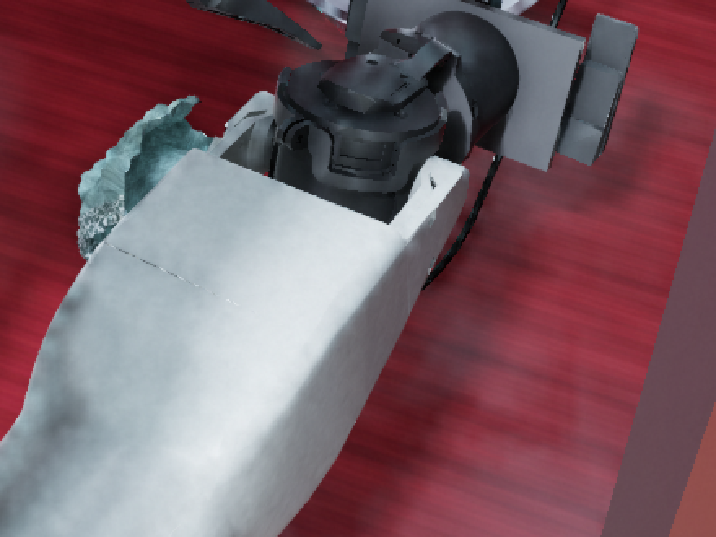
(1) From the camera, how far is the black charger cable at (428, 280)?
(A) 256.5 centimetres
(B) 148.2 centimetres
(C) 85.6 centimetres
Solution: C
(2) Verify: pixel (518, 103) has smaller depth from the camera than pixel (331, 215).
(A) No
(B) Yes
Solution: A
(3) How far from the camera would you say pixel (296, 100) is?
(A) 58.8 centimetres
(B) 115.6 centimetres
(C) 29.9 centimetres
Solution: A
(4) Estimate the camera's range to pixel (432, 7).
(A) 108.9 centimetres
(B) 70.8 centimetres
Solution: B
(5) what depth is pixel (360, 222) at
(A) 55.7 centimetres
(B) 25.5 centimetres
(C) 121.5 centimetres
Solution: A
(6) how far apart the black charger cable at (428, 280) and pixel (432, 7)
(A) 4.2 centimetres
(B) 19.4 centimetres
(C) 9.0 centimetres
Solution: B
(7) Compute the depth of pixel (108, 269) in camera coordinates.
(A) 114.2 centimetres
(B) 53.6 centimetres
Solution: B
